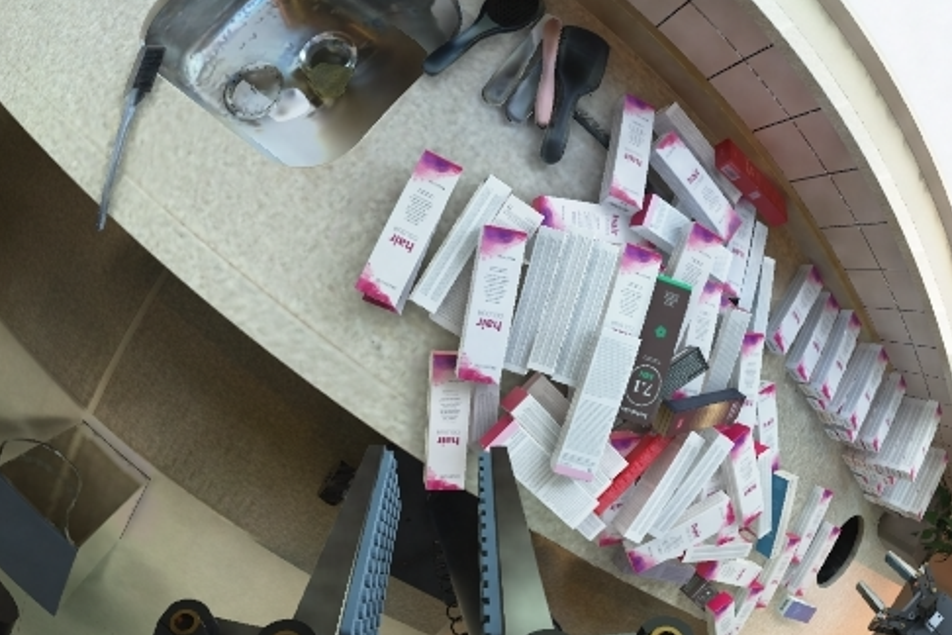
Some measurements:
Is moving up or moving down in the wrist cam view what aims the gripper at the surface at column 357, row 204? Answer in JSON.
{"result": "up"}
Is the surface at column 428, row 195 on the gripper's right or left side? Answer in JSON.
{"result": "left"}
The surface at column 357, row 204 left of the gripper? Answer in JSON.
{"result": true}
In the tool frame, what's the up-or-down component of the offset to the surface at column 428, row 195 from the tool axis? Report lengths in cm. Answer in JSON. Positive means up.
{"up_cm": 5.2}
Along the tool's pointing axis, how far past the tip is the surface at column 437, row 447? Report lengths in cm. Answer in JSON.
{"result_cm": 33.6}
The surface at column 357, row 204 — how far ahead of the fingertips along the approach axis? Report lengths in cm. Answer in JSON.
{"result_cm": 42.2}
